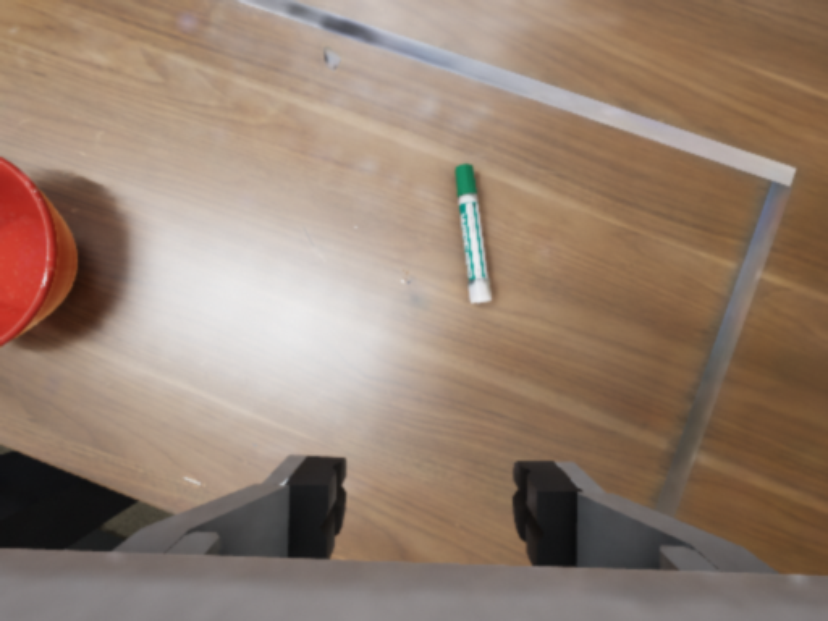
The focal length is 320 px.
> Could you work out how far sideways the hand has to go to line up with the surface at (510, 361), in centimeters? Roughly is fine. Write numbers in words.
right eight centimetres
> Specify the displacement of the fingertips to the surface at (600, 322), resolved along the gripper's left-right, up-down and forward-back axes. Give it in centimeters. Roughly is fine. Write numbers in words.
right sixteen centimetres; up four centimetres; forward twenty centimetres
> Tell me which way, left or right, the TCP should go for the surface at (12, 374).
left
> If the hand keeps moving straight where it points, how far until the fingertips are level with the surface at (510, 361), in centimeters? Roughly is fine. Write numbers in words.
twenty centimetres
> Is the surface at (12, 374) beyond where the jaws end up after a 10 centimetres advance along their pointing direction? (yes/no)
yes
